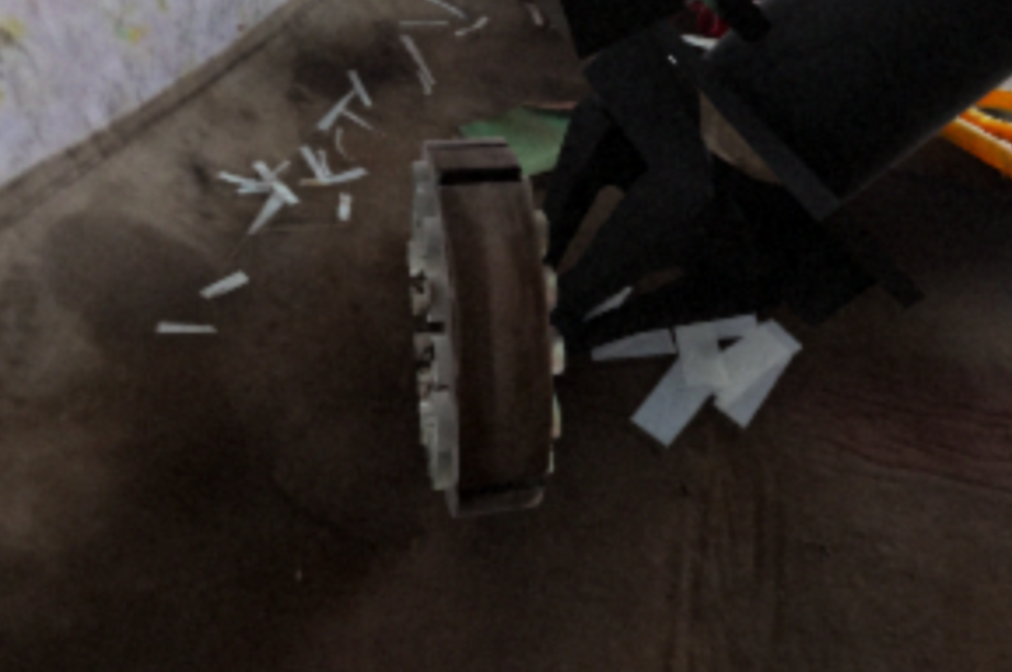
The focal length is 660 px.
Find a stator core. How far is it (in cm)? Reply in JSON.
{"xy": [506, 362], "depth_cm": 12.8}
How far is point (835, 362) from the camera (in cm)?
23.5
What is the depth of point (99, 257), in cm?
23.0
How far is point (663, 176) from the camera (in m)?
0.167
